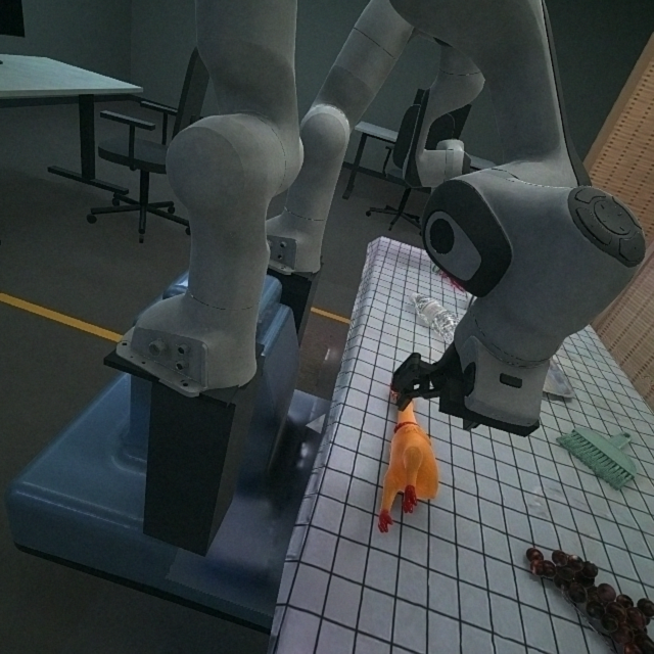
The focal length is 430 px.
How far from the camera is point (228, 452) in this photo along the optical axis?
737 mm

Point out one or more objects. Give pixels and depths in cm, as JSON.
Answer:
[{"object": "orange rubber chicken", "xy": [419, 462], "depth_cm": 54.8}, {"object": "clear plastic bottle", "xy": [432, 309], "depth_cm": 101.9}, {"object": "green hand brush", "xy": [598, 445], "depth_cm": 80.2}]

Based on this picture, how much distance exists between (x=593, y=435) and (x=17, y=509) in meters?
1.183

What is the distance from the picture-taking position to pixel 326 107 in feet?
2.912

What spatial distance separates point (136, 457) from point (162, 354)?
49.5 cm

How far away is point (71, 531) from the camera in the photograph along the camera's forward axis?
913mm

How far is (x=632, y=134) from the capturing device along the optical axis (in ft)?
5.050

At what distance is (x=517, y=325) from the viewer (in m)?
0.367

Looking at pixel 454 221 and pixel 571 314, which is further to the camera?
pixel 454 221

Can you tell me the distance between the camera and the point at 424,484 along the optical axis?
0.561 metres

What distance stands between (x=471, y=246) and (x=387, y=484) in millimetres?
344

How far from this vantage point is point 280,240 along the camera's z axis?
1.063 meters

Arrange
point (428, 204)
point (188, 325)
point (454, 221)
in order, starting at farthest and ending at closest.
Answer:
point (188, 325)
point (428, 204)
point (454, 221)

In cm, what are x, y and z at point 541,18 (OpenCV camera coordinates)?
(18.6, -26.7, 37.1)

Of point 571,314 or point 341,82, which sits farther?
point 341,82

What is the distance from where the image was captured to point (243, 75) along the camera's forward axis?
47.7 centimetres

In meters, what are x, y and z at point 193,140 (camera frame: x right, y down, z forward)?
(-0.136, -0.190, 0.434)

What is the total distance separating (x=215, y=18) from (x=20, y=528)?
1.068 m
